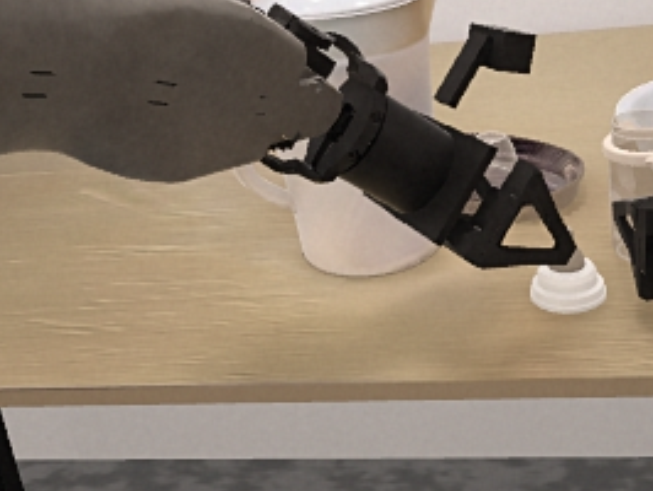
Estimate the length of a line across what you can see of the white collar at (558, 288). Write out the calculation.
True size ≈ 4.9 cm
Endpoints: (530, 294), (603, 281)
Size in pixels = √((603 − 530)² + (294 − 281)²) = 74 px
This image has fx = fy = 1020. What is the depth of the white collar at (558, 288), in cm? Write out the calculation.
Depth = focal length × true size ÷ size in pixels = 1020 × 4.9 ÷ 74 = 67.5 cm
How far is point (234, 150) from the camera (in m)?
0.49
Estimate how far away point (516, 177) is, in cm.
59.2
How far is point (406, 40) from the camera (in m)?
0.71
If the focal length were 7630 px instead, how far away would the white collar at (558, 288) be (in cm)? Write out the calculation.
Depth = focal length × true size ÷ size in pixels = 7630 × 4.9 ÷ 74 = 505.2 cm
